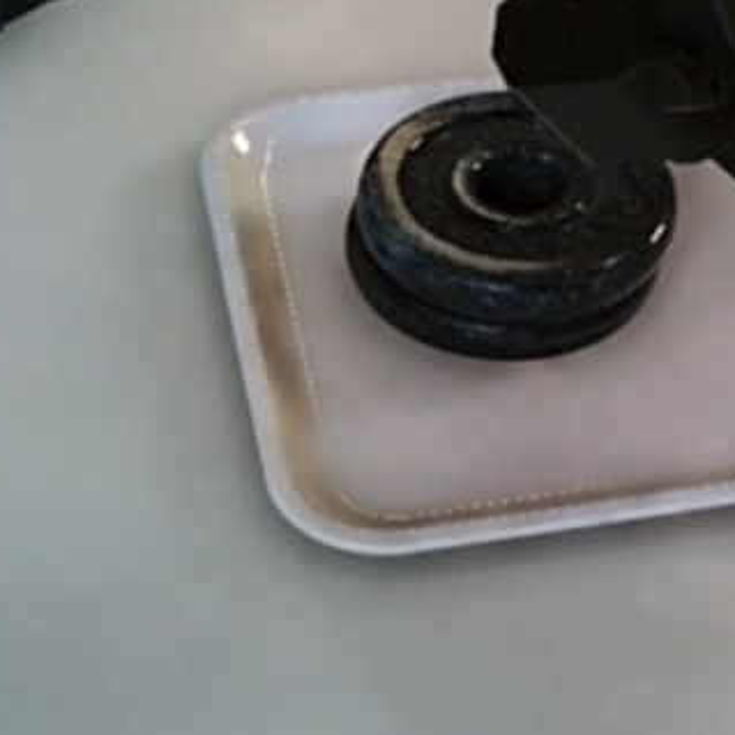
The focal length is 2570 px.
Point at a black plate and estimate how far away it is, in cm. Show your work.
Position in the image: (494, 256)
Endpoints: (371, 152), (648, 276)
Size in pixels = √((648 - 371)² + (276 - 152)²) = 303 px
Physical size ≈ 9.1 cm
Distance from the camera = focal length · physical size / size in pixels = 2570 · 9.1 / 303 = 77.2 cm
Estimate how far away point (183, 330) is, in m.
0.737
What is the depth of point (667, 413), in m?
0.717
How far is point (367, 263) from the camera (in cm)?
73.6
